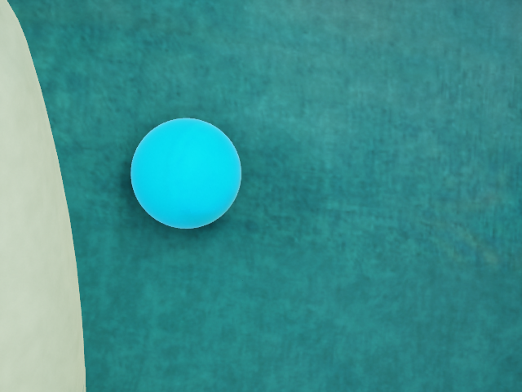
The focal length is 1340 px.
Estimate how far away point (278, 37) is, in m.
0.794
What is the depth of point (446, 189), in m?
0.788
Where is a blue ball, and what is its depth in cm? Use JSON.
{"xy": [192, 153], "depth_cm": 72.3}
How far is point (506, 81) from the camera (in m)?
0.796
